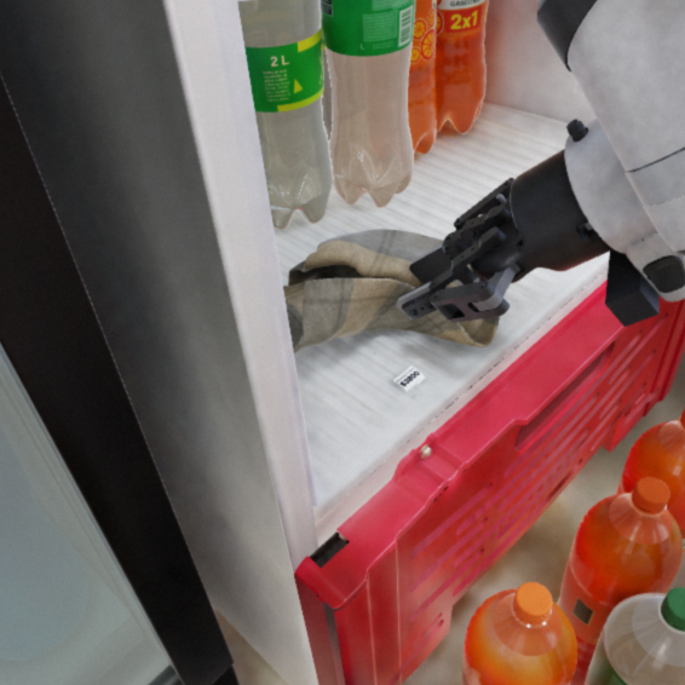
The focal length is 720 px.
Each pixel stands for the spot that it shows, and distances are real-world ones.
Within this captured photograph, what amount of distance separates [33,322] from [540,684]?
507mm

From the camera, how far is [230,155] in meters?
0.323

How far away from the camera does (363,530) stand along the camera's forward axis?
56.2cm

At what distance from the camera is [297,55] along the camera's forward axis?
0.659 m

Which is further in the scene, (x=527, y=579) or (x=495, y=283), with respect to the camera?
(x=527, y=579)

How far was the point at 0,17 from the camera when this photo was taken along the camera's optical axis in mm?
385

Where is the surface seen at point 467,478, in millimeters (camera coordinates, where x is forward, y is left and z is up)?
(619, -109, -118)

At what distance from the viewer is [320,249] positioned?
0.626m

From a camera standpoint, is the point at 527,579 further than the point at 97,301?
Yes

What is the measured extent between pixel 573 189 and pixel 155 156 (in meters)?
0.252

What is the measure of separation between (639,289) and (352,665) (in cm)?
37.9

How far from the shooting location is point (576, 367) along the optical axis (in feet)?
2.222

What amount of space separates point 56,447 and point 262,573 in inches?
14.01

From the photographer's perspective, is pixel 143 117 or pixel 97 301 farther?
pixel 97 301

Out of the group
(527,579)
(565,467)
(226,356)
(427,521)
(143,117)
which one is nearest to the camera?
(143,117)

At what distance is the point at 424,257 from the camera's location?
1.932ft

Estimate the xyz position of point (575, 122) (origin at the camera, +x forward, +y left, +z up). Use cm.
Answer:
(44.5, -14.4, 13.6)

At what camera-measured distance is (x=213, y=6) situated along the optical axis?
284 millimetres

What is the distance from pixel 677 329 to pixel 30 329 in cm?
83.1

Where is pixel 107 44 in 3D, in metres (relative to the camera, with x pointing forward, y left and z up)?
(0.316, 0.102, 0.129)

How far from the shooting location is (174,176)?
33.6 centimetres

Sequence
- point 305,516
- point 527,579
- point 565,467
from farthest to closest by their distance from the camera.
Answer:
point 527,579 → point 565,467 → point 305,516

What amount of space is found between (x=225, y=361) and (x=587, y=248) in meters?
0.244
